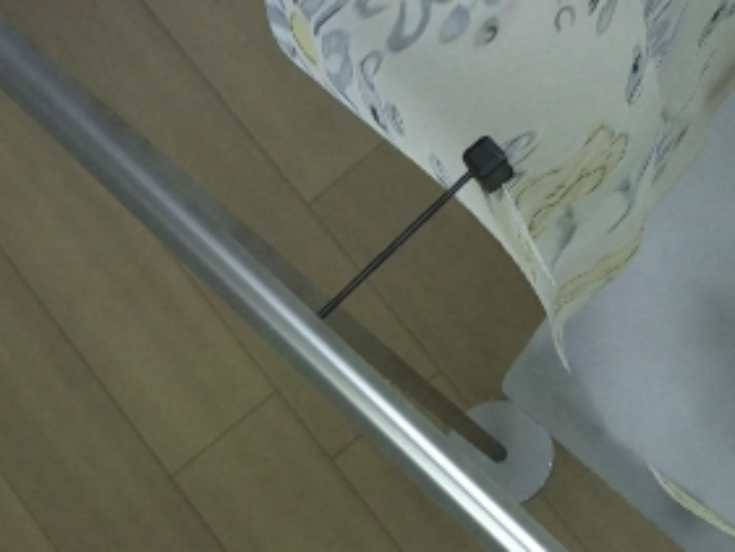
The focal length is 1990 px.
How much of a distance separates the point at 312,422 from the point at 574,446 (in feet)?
2.783

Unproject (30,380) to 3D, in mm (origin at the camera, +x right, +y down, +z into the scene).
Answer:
(-451, 139, 2632)

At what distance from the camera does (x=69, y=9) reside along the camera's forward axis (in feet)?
8.942

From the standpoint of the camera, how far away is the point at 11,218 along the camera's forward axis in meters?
2.683

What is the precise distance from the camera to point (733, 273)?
5.705 ft

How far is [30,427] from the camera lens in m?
2.619

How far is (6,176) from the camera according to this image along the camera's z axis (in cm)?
269.6

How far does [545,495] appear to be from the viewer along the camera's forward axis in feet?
8.104

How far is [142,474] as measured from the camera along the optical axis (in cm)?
257.6

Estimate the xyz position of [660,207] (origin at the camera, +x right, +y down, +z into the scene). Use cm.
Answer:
(25.4, -5.8, 176.2)

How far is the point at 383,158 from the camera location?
2596mm

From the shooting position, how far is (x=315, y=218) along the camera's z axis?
2.598 m

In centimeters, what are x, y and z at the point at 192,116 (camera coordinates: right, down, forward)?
(-23.4, -21.3, 265.9)
